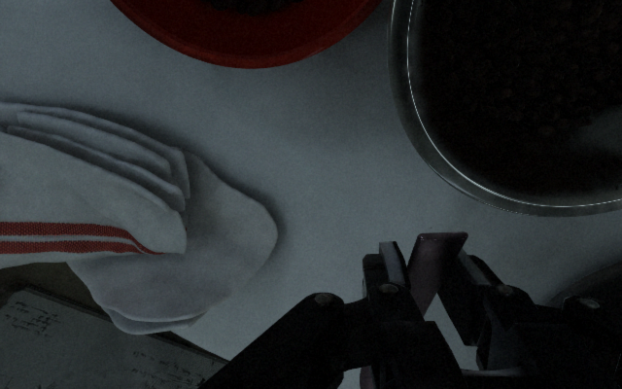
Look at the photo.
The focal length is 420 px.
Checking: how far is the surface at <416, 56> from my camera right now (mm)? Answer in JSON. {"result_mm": 205}
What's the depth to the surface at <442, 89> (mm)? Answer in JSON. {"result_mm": 239}
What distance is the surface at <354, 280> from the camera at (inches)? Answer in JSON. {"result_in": 14.4}
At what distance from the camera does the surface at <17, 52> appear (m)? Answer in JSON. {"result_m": 0.269}
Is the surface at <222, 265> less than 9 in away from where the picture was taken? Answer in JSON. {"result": false}
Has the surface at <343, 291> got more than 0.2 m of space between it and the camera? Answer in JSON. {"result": true}
